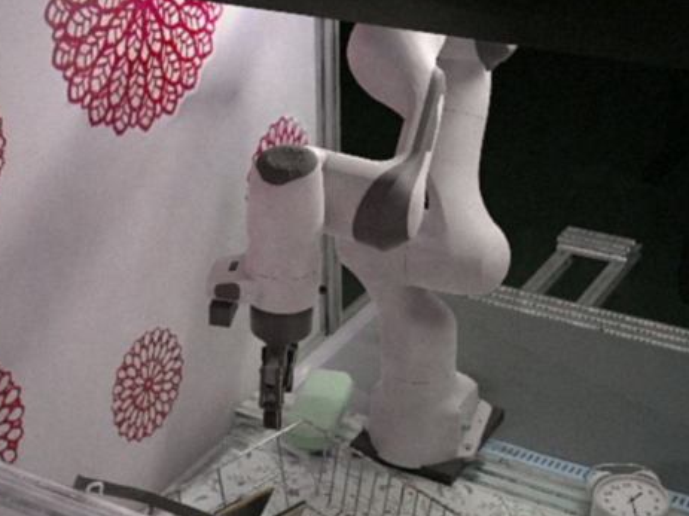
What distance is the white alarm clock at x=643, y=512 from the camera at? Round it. 1.8 meters
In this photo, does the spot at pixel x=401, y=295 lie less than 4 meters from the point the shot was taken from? yep
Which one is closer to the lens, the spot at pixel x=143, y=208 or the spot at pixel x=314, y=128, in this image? the spot at pixel x=143, y=208
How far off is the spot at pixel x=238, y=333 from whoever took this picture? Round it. 2.1 meters
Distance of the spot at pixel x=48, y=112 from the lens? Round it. 1.6 meters
